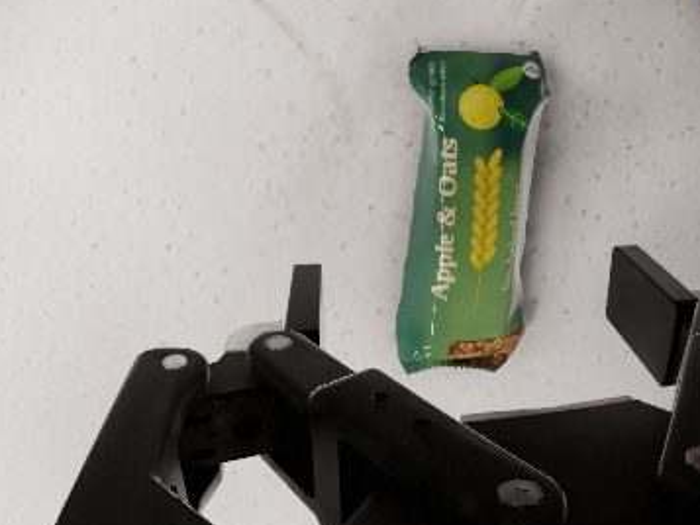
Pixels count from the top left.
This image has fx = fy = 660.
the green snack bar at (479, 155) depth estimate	22.0 cm.
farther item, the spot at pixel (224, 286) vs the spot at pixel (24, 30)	The spot at pixel (224, 286).
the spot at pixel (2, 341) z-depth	27.7 cm.
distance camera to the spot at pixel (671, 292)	13.3 cm.
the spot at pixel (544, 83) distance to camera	22.3 cm.
